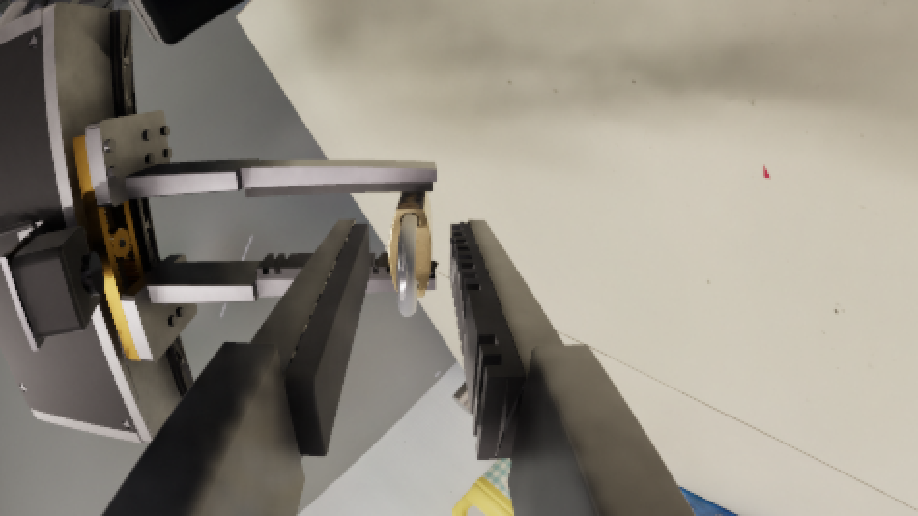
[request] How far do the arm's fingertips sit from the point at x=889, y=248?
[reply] 201 mm.
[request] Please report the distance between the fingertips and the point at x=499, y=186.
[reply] 244 mm.
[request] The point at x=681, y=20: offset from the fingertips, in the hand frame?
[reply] Right 105 mm, up 72 mm and forward 70 mm.
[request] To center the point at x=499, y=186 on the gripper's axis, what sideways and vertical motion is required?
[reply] Right 63 mm and down 34 mm.
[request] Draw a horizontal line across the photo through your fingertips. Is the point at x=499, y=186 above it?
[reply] Yes.
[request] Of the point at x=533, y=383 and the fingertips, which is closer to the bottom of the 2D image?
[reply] The point at x=533, y=383.
